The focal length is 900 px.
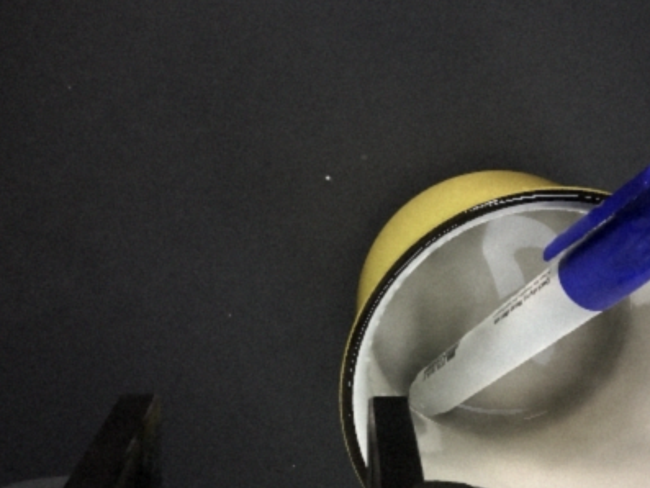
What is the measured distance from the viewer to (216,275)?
29.0 cm

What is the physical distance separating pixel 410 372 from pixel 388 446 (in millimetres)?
151

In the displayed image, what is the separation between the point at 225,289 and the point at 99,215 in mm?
46

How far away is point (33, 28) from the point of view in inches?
10.84

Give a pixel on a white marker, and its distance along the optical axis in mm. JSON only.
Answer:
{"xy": [482, 364], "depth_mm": 237}

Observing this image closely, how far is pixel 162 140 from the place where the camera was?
28.2 centimetres

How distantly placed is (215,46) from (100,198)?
0.198 feet

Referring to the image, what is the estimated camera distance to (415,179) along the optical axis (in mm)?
282

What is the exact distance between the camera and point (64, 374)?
29.9cm

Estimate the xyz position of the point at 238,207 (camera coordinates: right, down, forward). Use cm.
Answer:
(-2.8, -1.2, 28.5)

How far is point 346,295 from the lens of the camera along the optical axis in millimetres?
291

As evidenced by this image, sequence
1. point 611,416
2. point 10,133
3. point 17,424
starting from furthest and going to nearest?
1. point 17,424
2. point 10,133
3. point 611,416

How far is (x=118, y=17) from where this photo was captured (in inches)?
10.79

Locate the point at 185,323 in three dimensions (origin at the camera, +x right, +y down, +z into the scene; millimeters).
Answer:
(-45, 26, 294)

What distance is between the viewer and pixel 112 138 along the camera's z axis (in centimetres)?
28.2

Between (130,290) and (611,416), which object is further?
(130,290)

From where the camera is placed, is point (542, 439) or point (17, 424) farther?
point (17, 424)

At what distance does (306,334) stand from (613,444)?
101 mm
